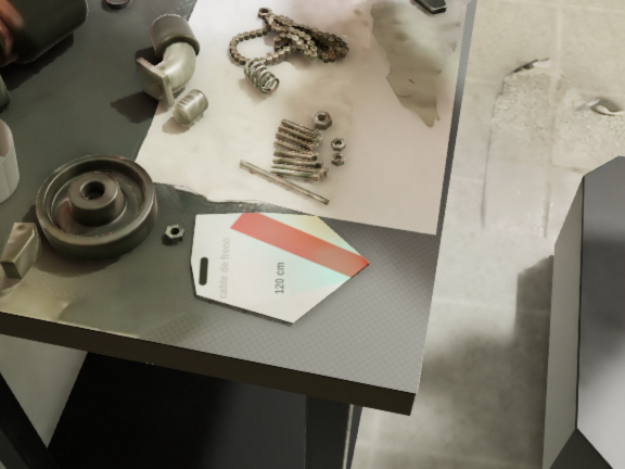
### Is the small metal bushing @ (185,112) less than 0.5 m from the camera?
No

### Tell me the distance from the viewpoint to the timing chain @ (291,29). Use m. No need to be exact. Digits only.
0.82

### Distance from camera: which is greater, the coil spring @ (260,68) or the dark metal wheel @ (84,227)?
coil spring

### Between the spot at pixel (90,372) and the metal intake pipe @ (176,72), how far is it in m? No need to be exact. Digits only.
0.66

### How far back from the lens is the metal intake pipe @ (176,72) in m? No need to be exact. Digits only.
0.77

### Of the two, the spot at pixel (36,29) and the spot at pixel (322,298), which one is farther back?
spot at pixel (36,29)

